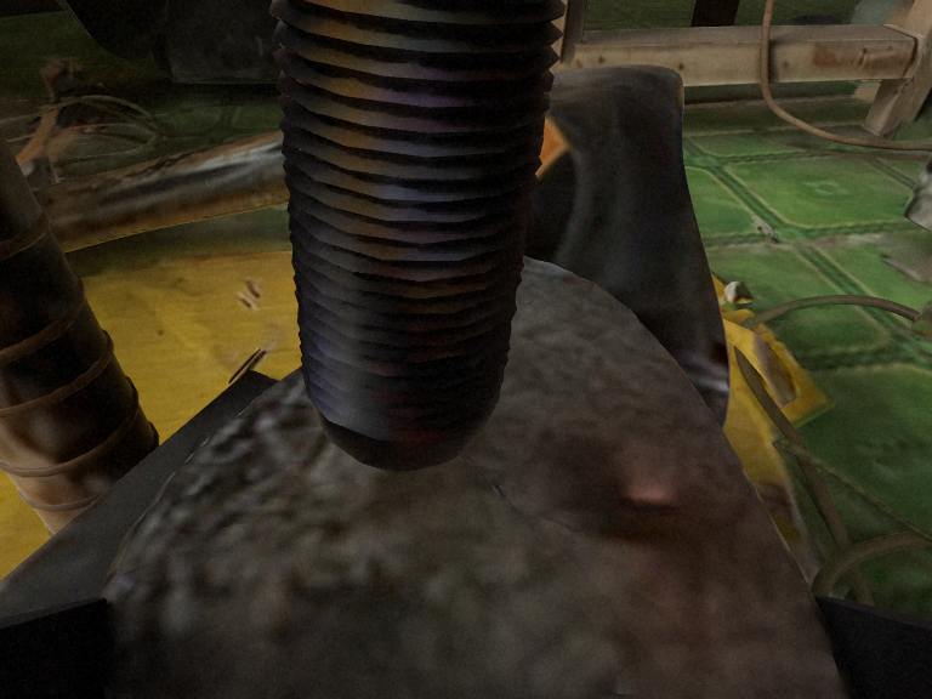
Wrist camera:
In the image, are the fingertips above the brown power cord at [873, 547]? No.
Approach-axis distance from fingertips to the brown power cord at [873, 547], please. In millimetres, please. Around 158 millimetres to go.
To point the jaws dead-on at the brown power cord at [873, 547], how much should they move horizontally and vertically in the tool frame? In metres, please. The alignment correction needed for the brown power cord at [873, 547] in the gripper's own frame is 0.163 metres to the right and 0.064 metres down.
